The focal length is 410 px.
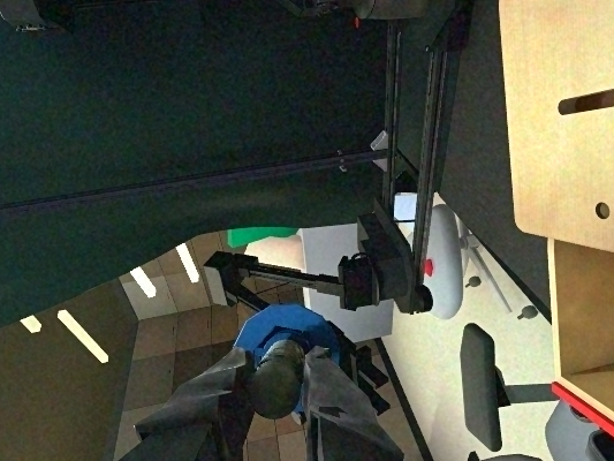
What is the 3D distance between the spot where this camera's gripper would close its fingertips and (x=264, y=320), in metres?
0.03

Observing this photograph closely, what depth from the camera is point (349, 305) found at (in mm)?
784

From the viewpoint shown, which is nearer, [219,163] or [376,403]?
[376,403]

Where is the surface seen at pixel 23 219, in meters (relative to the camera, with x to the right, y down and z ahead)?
(-0.513, -0.020, 0.754)

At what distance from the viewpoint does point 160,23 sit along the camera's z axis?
658 mm

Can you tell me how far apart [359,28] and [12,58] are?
20.67 inches

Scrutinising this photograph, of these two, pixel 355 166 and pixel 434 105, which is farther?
pixel 355 166

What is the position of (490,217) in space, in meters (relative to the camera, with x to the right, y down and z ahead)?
(0.222, -0.016, 0.490)

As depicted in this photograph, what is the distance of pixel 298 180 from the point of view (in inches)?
31.98

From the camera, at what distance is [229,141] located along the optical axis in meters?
0.71

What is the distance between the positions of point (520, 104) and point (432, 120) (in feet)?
1.10

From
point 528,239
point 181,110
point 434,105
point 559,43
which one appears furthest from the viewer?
point 181,110

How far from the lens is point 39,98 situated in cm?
62.7

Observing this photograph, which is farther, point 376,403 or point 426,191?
point 426,191

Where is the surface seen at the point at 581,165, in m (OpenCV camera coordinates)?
(0.139, -0.033, 0.204)

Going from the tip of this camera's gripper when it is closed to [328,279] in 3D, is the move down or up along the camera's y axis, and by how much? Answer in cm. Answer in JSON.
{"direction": "down", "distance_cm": 6.0}

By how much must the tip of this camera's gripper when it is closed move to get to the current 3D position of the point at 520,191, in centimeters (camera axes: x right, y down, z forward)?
(14.1, -5.7, 15.3)

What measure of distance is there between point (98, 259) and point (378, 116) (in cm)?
63.4

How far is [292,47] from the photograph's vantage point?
0.67 metres

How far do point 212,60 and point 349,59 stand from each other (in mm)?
226

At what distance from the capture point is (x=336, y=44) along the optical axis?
2.223 feet

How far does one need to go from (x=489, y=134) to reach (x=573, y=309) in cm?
26.3

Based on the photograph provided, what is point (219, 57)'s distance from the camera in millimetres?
665

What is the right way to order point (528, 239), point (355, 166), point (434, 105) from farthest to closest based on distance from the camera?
point (355, 166) → point (434, 105) → point (528, 239)

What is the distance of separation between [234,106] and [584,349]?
0.59 m

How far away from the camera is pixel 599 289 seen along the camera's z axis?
0.847 feet

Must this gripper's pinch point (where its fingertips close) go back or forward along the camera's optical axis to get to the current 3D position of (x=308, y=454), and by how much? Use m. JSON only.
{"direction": "back", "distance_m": 0.023}
